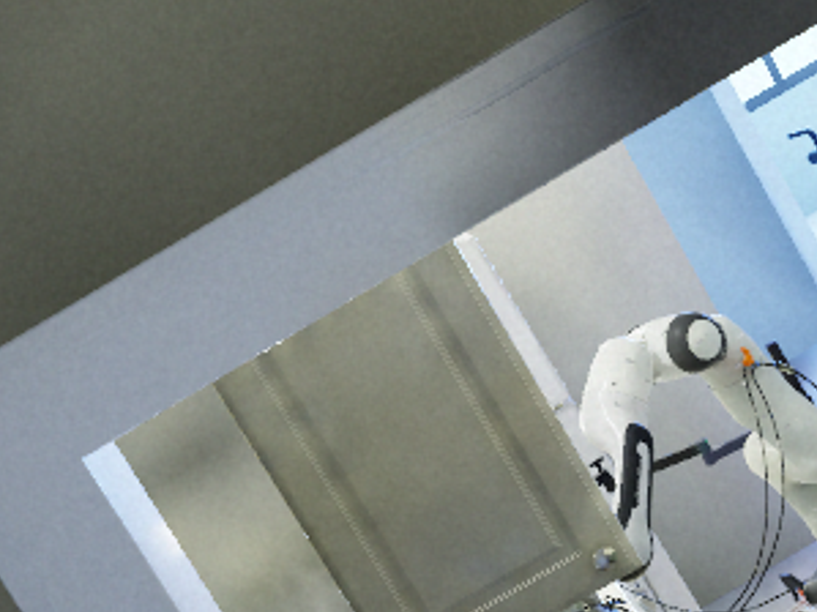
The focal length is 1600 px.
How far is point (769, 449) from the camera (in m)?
2.852
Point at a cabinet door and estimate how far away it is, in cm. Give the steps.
Location: (392, 484)
Edge pixels: (312, 541), (548, 402)
Size in pixels = sqrt((548 - 312)^2 + (541 - 402)^2) = 274 px
Actual size: about 37.5 cm
Depth = focal length * actual size / size in pixels = 1600 * 37.5 / 274 = 219.0 cm
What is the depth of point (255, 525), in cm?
218.9
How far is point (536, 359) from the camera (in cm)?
447.4
